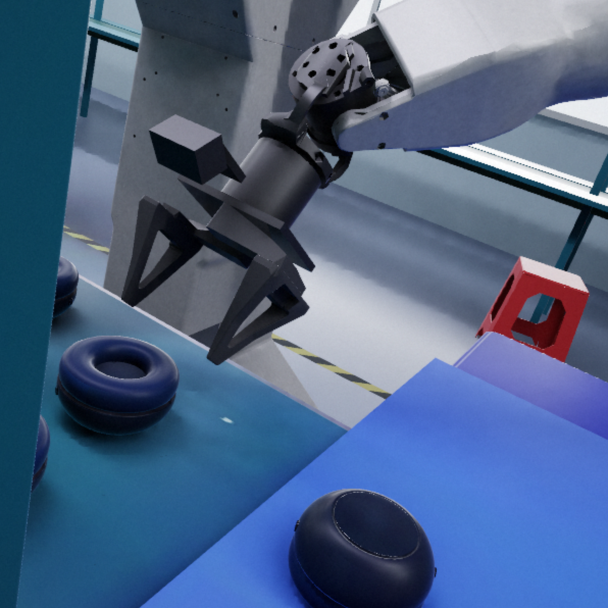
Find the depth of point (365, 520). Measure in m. 0.345
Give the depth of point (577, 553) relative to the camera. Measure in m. 0.448
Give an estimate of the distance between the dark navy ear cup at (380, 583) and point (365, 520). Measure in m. 0.035
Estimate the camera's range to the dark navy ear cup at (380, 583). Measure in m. 0.319
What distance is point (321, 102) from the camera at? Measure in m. 0.455
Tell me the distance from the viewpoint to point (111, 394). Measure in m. 0.399
